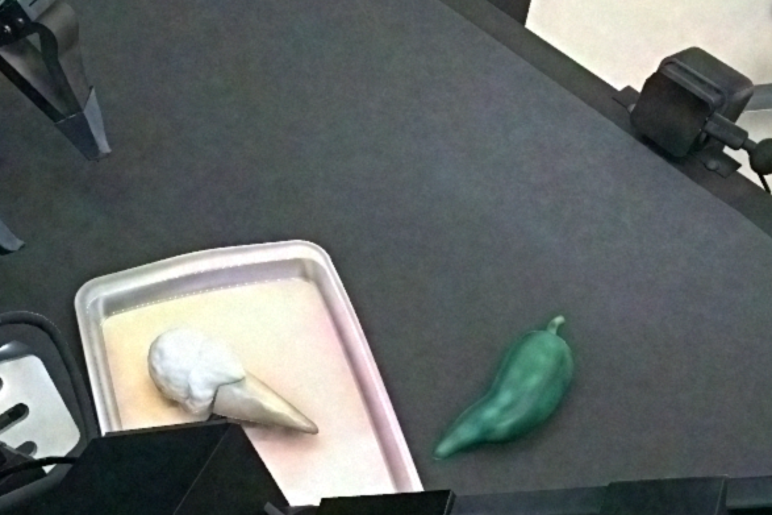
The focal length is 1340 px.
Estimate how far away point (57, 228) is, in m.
0.789
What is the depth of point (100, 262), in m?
0.772
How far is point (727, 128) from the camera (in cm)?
77.9
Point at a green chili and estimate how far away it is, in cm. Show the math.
Location: (516, 403)
Edges: (493, 383), (542, 422)
Size in pixels = √((542 - 493)² + (422 - 383)²) = 63 px
Actual size ≈ 3.2 cm
Distance from the camera = focal length · actual size / size in pixels = 1340 · 3.2 / 63 = 68.1 cm
